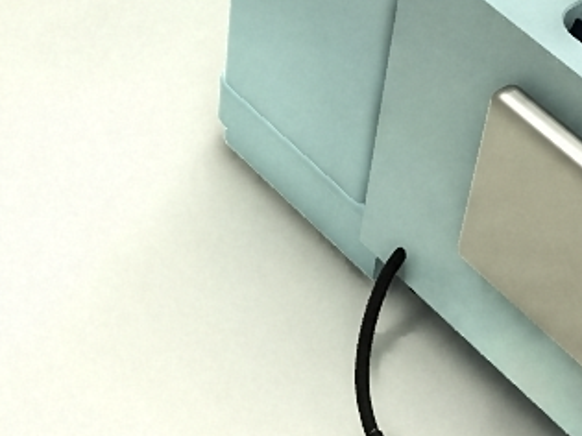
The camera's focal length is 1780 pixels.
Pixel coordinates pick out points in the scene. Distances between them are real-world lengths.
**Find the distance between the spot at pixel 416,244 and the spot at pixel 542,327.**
approximately 97 mm

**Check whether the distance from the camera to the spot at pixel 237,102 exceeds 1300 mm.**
nope

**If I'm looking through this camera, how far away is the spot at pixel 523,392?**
approximately 809 mm

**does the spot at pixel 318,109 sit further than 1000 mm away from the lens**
nope

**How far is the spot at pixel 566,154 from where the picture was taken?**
approximately 696 mm

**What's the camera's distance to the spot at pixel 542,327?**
approximately 753 mm

